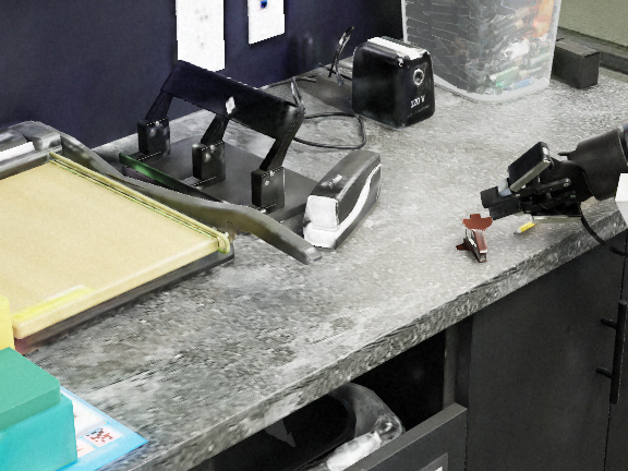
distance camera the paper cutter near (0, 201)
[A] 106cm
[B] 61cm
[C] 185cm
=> C
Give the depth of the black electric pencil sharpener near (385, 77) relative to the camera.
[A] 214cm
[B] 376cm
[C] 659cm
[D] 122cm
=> A
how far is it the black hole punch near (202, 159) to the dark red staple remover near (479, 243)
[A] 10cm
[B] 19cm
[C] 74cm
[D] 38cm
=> D
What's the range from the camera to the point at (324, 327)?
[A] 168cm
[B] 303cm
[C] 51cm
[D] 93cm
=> A
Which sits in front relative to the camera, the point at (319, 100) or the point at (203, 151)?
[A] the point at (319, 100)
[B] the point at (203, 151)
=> B
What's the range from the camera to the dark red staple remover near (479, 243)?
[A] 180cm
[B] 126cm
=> A
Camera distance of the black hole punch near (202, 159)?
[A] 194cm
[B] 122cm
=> A
